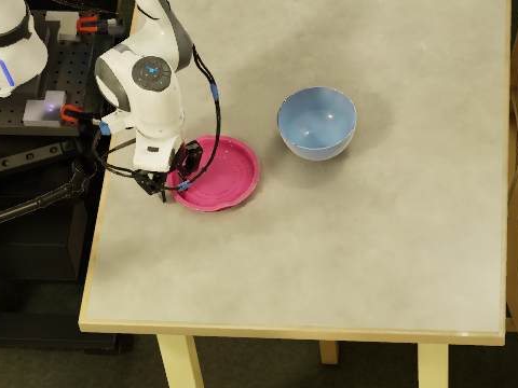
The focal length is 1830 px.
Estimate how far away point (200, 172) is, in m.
3.284
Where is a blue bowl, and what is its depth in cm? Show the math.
Pixel: (321, 109)
Endpoints: (277, 123), (355, 123)
Span in pixels = 355 - 277 = 78 px
True span: about 14.7 cm
Depth = focal length * true span / span in pixels = 1830 * 14.7 / 78 = 344.9 cm
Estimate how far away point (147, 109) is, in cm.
313.8
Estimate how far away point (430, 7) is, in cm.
364.5
